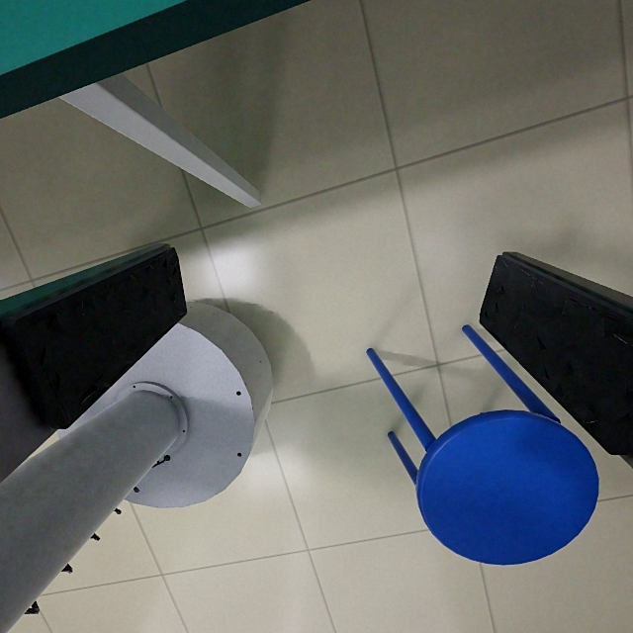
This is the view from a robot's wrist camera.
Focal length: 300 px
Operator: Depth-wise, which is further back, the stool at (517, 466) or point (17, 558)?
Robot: The stool at (517, 466)
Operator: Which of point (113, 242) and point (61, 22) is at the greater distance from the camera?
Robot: Point (113, 242)
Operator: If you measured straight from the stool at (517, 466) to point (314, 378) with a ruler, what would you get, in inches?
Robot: ~23.3 inches
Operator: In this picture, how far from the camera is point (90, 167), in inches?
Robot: ~35.1 inches
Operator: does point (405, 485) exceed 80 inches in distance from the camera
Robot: Nope
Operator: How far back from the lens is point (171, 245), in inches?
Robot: ~36.3 inches
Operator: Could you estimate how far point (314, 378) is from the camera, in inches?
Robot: ~38.5 inches
